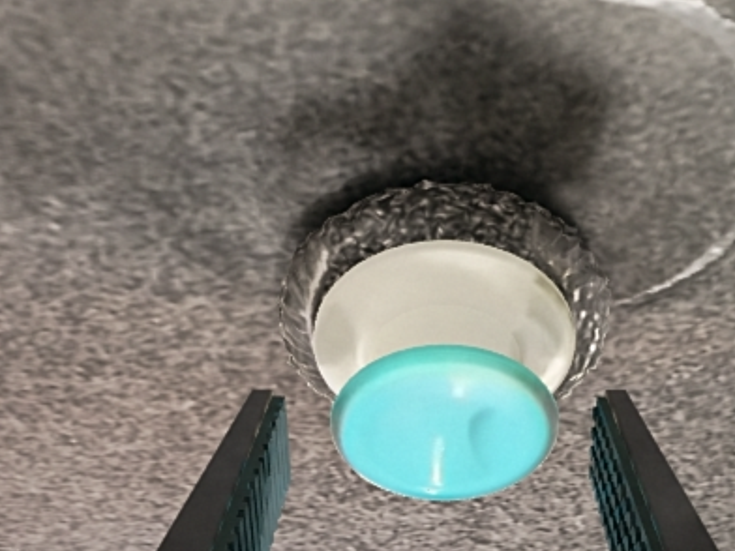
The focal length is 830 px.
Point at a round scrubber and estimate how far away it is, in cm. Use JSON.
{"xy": [413, 351], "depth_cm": 18.1}
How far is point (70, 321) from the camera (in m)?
0.237
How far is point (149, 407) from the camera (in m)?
0.260
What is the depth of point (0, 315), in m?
0.235
